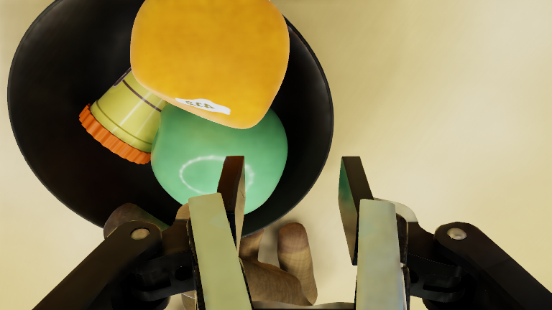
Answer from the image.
In order to align with the orange fruit, should the arm translate left or right? Return JSON.
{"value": "left"}
how much left or right till im lined up with point (5,283)
Measure in cm. Return JSON. Count right as positive.
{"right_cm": -24.1}
Is point (210,95) leftward or rightward of the gripper? Return JSON.
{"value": "left"}
I want to point straight at the orange fruit. In my camera view, up or down? Return JSON.
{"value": "up"}
